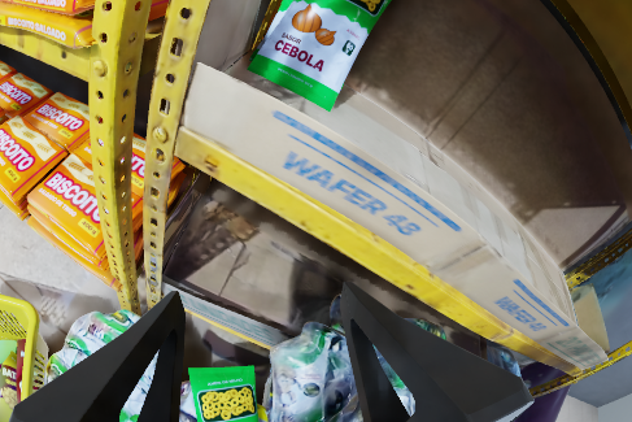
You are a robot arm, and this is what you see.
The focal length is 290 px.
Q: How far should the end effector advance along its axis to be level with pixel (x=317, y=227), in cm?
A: around 12.8 cm
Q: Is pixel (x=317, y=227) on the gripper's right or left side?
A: right
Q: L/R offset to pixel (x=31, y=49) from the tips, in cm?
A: 21.9 cm to the left
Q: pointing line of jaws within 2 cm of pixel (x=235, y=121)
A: no
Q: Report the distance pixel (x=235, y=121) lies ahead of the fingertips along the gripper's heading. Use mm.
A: around 129 mm
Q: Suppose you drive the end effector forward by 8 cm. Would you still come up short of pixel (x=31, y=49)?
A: yes
